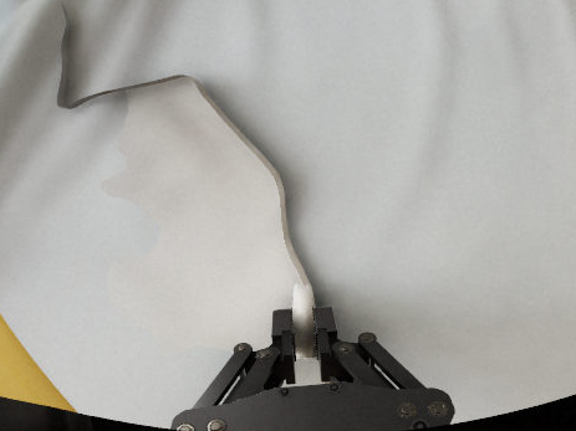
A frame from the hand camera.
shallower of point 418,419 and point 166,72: Point 418,419
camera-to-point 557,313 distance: 7.0 inches
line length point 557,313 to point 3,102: 13.8 inches
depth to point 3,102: 7.3 inches
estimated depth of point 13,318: 7.0 inches
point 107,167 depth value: 7.4 inches
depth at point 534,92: 7.7 inches
